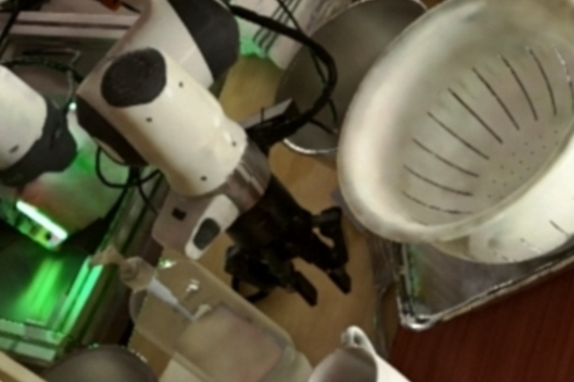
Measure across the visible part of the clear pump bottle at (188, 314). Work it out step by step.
True size ≈ 9.6 cm
Edges: (161, 349), (217, 277)
Size in the image = √((217 - 161)² + (349 - 277)²) = 91 px
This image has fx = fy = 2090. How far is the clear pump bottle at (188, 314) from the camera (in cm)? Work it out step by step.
Depth = focal length · true size / size in the image = 2090 · 9.6 / 91 = 220.5 cm
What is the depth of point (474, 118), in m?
1.976
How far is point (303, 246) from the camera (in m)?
2.068
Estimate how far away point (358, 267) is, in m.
2.291
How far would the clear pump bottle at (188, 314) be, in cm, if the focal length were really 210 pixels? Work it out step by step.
Depth = focal length · true size / size in the image = 210 · 9.6 / 91 = 22.2 cm
